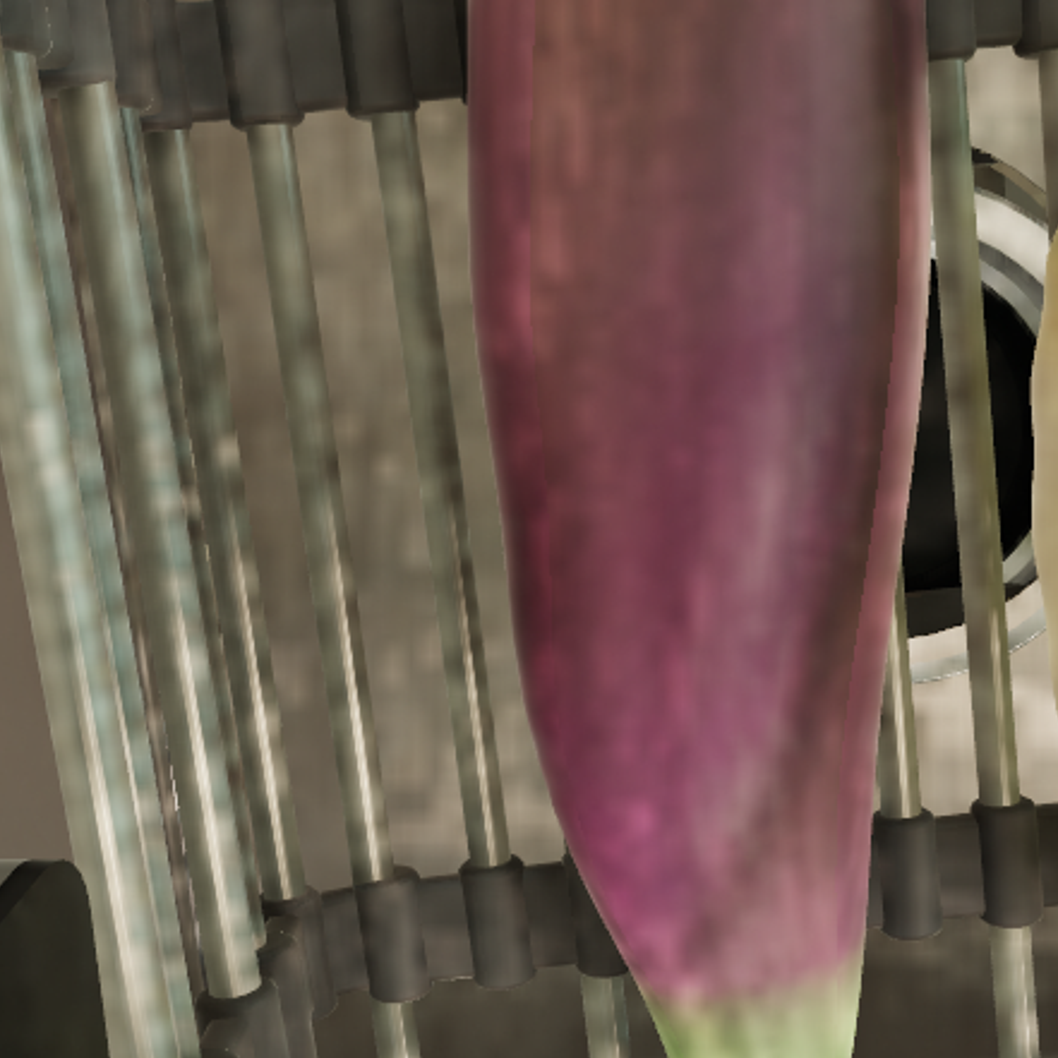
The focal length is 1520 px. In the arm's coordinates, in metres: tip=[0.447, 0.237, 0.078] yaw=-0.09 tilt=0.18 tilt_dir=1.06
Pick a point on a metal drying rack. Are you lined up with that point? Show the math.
Metal drying rack: pixel (37, 8)
Going straight down, the gripper lands at: (631, 725)
Offset right in the picture ≈ -0.052 m
Offset up in the picture ≈ 0.067 m
Picture right, in the arm's axes = (cos(yaw), sin(yaw)) = (cos(-0.09), sin(-0.09)) = (0.996, -0.090)
Picture up, in the arm's axes = (-sin(yaw), cos(yaw)) = (0.090, 0.996)
Move = offset right · picture right + offset up · picture up = -0.052 · (0.996, -0.090) + 0.067 · (0.090, 0.996) = (-0.046, 0.071) m
New position = tip + move = (0.447, 0.237) + (-0.046, 0.071) = (0.401, 0.308) m
Distance to move = √((-0.046)² + 0.071²) = 0.085 m
Lined up (within 0.02 m)? 0.085 ≥ 0.02, so no
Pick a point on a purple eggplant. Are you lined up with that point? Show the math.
Purple eggplant: pixel (747, 92)
Going straight down, the gripper lands at: (631, 725)
Offset right in the picture ≈ 0.011 m
Offset up in the picture ≈ 0.061 m
Picture right, in the arm's axes = (cos(yaw), sin(yaw)) = (cos(-0.09), sin(-0.09)) = (0.996, -0.090)
Picture up, in the arm's axes = (-sin(yaw), cos(yaw)) = (0.090, 0.996)
Move = offset right · picture right + offset up · picture up = 0.011 · (0.996, -0.090) + 0.061 · (0.090, 0.996) = (0.016, 0.060) m
New position = tip + move = (0.447, 0.237) + (0.016, 0.060) = (0.463, 0.297) m
Distance to move = √(0.016² + 0.060²) = 0.062 m
Lined up (within 0.02 m)? 0.062 ≥ 0.02, so no
